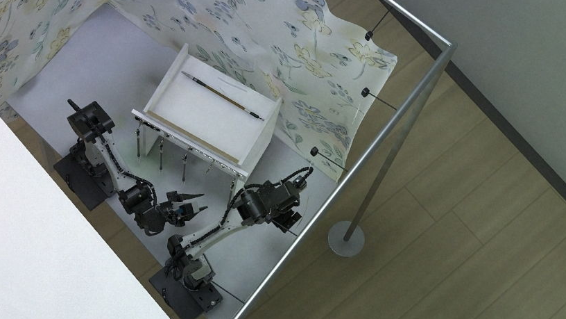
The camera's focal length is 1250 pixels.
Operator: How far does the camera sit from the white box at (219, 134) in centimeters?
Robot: The distance between the lens and the white box at (219, 134) is 358 centimeters.
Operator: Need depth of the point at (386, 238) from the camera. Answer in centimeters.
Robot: In this image, the depth of the point at (386, 238) is roughly 463 centimeters.
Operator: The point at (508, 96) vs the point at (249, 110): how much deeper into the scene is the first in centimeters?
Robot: Depth-wise, the point at (508, 96) exceeds the point at (249, 110) by 105 centimeters.
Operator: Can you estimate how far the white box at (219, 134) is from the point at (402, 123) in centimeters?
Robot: A string stretched from the point at (402, 123) to the white box at (219, 134) would measure 137 centimeters.
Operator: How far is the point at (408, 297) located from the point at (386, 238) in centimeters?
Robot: Measured point to point, the point at (408, 297) and the point at (386, 238) are 24 centimeters apart.
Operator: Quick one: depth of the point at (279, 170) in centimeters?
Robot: In this image, the depth of the point at (279, 170) is roughly 390 centimeters.
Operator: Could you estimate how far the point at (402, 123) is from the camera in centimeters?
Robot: The distance between the camera and the point at (402, 123) comes out to 478 centimeters.
